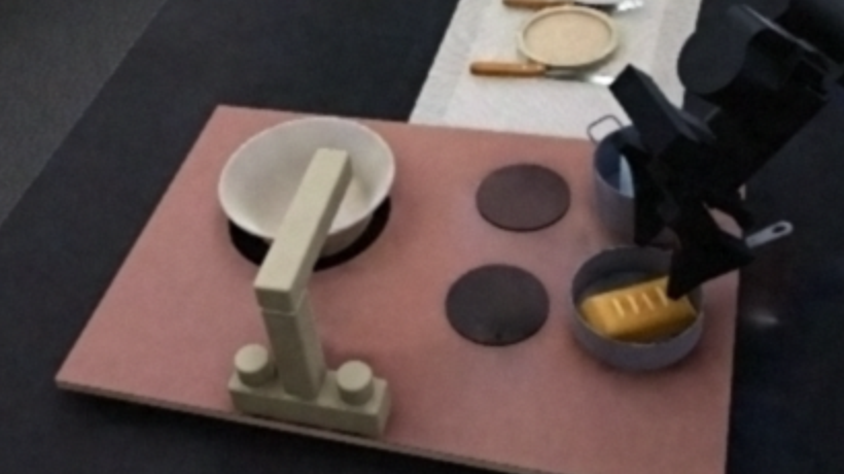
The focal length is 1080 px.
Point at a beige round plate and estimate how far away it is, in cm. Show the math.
Pixel: (569, 34)
Edge pixels: (515, 38), (619, 38)
Apparent span = 619 - 515 = 104 px
True span ≈ 12.9 cm
Distance = focal length * true span / apparent span = 1080 * 12.9 / 104 = 134.0 cm
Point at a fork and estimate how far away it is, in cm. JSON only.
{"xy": [546, 5], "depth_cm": 143.6}
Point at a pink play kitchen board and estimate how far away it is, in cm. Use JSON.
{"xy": [408, 324], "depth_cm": 102.1}
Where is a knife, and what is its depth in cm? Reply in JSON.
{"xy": [499, 66], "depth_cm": 134.2}
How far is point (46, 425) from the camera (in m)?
1.043
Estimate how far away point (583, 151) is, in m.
1.167
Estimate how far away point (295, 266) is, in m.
0.852
